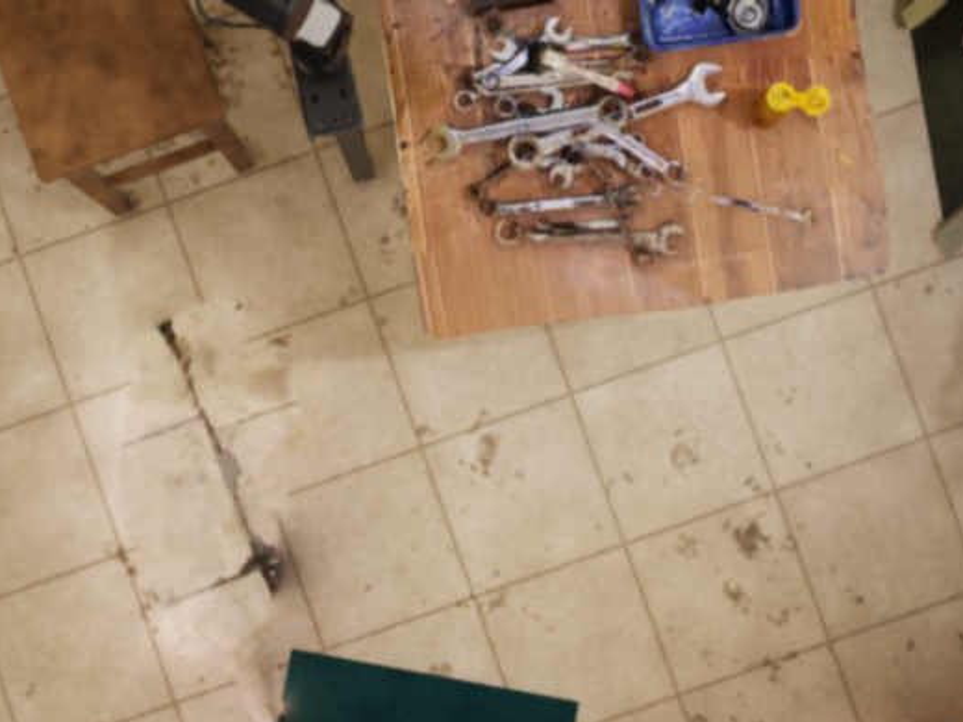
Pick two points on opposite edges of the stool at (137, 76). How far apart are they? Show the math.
Real size ≈ 31.8 cm
Endpoints: (16, 119), (205, 53)
Apparent size = sqrt((205 - 16)^2 + (119 - 53)^2) = 200 px
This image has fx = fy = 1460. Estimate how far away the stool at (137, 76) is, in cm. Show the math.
Depth = focal length * real size / apparent size = 1460 * 31.8 / 200 = 232.1 cm
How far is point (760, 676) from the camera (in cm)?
273.9
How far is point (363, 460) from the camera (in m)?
2.765
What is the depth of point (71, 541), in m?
2.775
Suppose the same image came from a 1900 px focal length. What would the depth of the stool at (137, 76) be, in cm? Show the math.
Depth = focal length * real size / apparent size = 1900 * 31.8 / 200 = 302.1 cm
